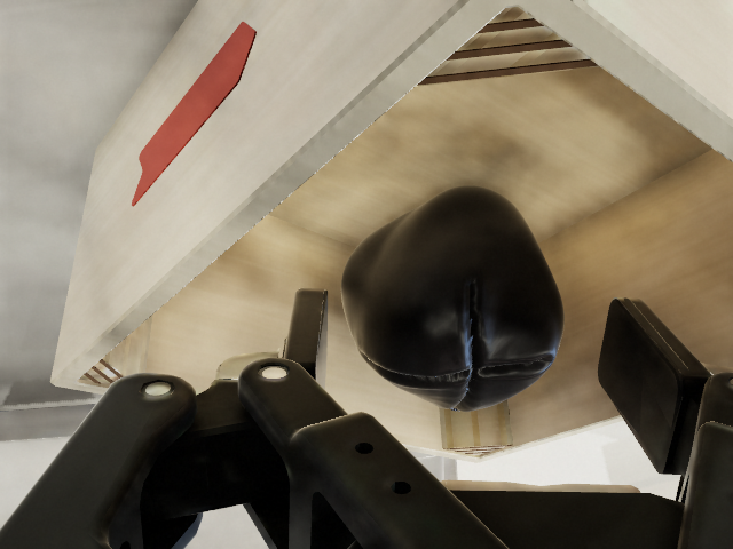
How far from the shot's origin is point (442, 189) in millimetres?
195

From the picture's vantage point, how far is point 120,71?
0.158 m

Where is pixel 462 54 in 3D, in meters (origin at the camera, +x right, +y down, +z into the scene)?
(0.010, -0.023, 0.073)

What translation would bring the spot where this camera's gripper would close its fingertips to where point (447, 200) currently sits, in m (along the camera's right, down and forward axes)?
(-0.002, -0.030, 0.003)

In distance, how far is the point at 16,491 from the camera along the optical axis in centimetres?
26.0

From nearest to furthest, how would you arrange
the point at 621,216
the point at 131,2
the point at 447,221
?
1. the point at 131,2
2. the point at 447,221
3. the point at 621,216

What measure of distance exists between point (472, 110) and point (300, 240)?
0.067 m

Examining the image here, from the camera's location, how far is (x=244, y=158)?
0.098 metres

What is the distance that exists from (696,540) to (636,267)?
0.402 feet

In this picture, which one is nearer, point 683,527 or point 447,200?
point 683,527

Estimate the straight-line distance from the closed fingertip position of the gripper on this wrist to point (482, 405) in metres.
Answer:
0.030

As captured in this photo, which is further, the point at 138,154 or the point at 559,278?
the point at 559,278

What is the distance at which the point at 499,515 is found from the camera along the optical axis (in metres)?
0.092

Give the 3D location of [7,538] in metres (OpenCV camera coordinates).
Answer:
(-0.041, 0.030, 0.081)

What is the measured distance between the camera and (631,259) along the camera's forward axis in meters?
0.194

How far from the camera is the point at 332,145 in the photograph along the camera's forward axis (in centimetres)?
8.3

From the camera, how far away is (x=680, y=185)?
18.8 centimetres

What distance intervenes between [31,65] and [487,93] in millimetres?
102

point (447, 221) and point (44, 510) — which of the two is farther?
point (447, 221)

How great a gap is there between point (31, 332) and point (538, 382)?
197mm

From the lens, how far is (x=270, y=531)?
0.378 ft

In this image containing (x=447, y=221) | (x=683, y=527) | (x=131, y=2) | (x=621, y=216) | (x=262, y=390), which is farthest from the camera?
(x=621, y=216)

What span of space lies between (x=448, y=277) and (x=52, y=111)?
0.103 metres

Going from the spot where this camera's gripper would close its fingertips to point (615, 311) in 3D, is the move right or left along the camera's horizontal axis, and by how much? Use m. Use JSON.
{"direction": "right", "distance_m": 0.034}

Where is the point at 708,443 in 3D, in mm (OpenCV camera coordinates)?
(47, 23, 97)

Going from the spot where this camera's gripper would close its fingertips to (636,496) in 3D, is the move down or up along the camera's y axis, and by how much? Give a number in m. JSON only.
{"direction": "down", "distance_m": 0.019}

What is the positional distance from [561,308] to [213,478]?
10.3 centimetres
